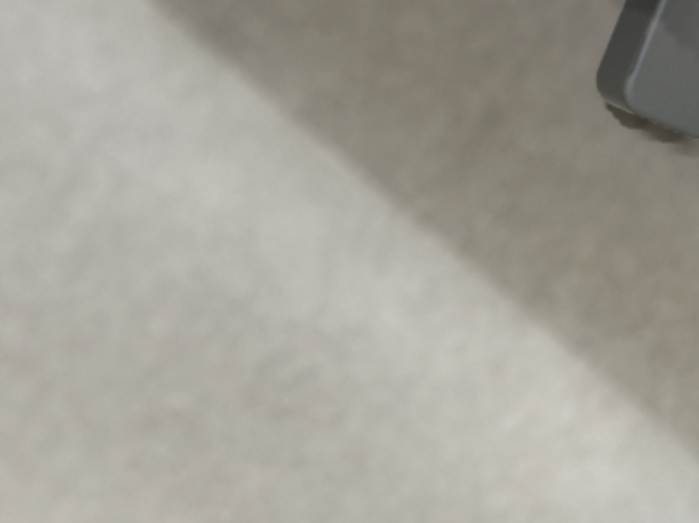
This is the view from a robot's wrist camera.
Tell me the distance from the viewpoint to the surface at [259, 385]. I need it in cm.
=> Looks like 67.7 cm.
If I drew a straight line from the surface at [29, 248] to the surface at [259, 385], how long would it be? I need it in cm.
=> The distance is about 11.3 cm.
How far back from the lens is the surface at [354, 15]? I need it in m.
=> The camera is 0.645 m from the surface at [354, 15].
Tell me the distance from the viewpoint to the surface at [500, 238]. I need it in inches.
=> The depth is 27.0 in.
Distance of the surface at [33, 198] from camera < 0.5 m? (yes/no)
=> No
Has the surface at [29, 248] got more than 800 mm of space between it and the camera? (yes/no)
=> No
